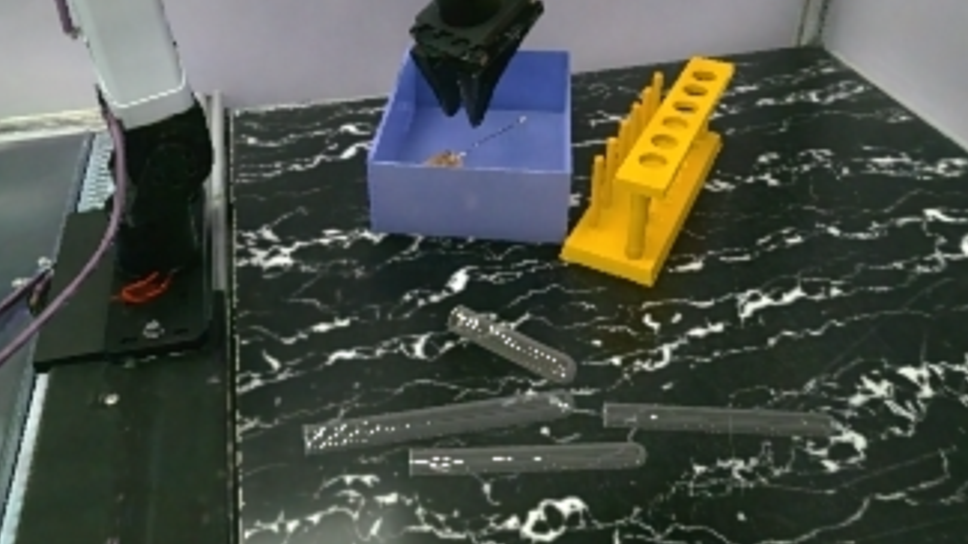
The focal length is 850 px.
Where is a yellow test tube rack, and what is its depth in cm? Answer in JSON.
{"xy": [670, 168], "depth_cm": 65.0}
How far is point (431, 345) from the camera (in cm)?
62.4
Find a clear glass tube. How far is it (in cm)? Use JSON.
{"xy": [380, 428], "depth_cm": 54.0}
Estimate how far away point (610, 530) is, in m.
0.496
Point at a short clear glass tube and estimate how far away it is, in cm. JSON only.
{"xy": [557, 360], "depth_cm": 58.3}
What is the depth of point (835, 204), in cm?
76.1
